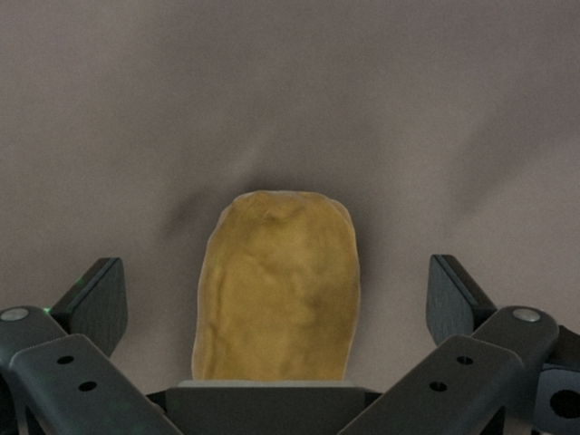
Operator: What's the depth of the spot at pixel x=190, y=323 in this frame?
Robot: Roughly 18.4cm
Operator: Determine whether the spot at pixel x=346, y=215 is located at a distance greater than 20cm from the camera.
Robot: Nope
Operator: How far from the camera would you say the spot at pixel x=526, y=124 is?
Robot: Roughly 17.4cm
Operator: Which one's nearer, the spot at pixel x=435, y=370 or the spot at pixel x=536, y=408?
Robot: The spot at pixel x=435, y=370
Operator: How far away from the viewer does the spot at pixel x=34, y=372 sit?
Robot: Roughly 7.9cm
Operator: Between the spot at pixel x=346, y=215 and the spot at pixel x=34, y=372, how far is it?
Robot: Roughly 9.5cm
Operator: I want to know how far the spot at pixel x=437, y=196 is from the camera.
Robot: Roughly 17.8cm
